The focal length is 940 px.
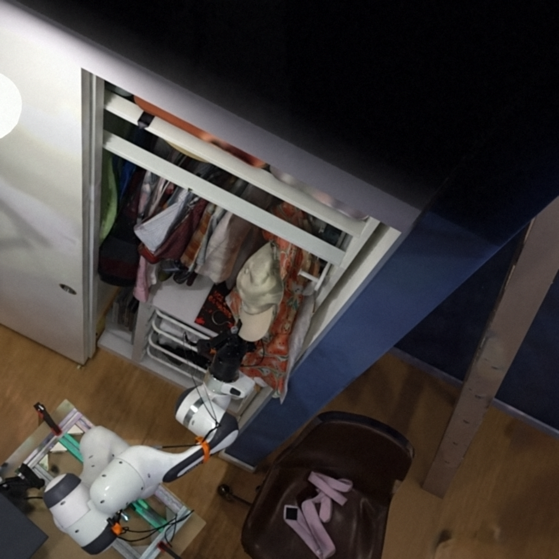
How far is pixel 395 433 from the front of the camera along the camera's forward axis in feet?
10.569

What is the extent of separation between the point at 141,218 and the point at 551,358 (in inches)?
69.82

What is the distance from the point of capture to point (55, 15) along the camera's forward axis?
61.65 inches

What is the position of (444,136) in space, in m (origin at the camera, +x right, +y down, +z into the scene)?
(0.241, -0.209, 1.385)

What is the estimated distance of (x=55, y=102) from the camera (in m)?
2.008

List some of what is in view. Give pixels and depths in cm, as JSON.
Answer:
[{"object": "beige cap", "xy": [260, 303], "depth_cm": 233.6}, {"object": "office chair", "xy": [378, 464], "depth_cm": 336.1}, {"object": "pink fabric strip", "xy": [297, 522], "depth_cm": 344.7}]

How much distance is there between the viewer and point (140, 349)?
377.2cm

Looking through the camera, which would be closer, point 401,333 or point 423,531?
point 401,333

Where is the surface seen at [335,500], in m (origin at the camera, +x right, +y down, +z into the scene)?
(0.208, 0.825, 3.519)

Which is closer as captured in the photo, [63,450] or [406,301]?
[406,301]

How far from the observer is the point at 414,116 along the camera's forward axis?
1.375 m

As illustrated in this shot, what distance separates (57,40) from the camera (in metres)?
1.634

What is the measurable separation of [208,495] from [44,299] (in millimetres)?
1122

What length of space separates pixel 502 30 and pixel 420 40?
0.120 meters

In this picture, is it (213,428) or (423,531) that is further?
(423,531)

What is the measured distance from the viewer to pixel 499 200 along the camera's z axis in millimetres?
1480

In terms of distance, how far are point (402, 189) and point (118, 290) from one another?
8.936ft

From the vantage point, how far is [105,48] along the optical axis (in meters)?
1.586
